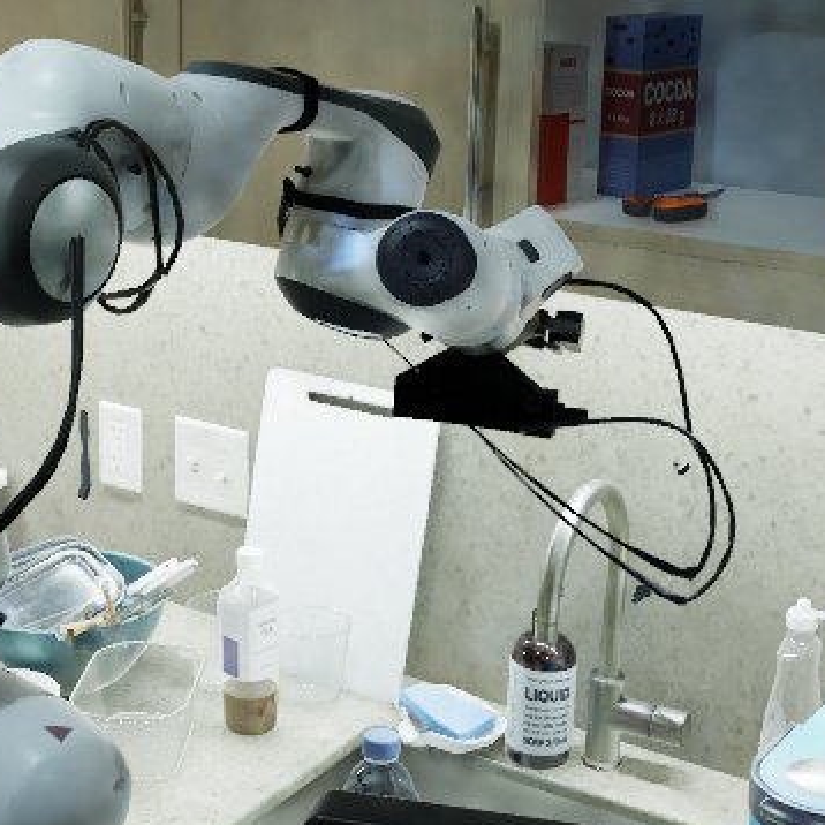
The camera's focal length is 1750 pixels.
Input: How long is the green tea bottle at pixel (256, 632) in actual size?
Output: 20 centimetres
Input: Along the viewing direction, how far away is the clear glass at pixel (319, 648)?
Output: 203 centimetres
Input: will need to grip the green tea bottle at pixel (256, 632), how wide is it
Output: 6 centimetres
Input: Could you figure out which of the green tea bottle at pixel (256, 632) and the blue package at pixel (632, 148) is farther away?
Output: the green tea bottle
